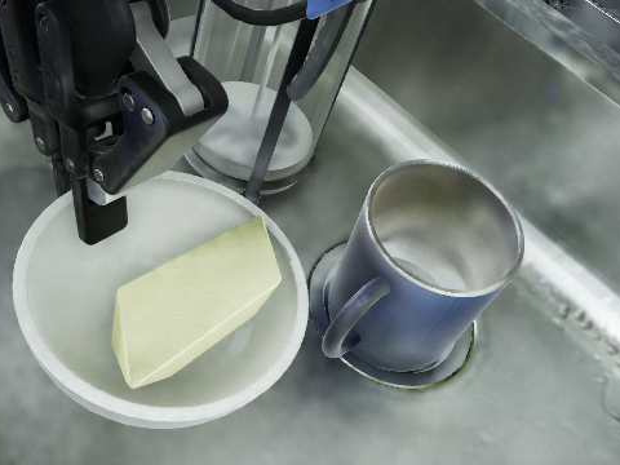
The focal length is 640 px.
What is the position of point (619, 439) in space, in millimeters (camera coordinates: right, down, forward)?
(190, 128, 394)

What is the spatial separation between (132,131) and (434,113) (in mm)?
320

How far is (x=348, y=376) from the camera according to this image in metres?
0.371

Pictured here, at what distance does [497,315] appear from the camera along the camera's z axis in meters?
0.434

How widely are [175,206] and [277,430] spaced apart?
0.130 metres

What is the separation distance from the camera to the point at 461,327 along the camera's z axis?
0.354m

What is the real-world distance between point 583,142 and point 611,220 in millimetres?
55

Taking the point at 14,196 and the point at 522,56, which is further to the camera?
the point at 522,56

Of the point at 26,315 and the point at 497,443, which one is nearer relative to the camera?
the point at 26,315

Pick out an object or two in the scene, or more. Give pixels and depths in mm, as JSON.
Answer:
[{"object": "dark blue mug", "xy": [420, 231], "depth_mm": 413}, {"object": "yellow sponge", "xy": [185, 309], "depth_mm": 251}]

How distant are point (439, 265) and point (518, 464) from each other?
0.129 meters

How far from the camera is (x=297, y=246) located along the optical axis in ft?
1.390

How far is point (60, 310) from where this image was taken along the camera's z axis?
0.877 feet

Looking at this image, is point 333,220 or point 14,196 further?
point 333,220

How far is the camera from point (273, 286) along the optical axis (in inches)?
10.17

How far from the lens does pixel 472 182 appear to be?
1.200 feet

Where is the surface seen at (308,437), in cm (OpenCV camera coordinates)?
(-0.1, 10.8, 33.9)

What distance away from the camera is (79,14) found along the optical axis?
0.649 ft
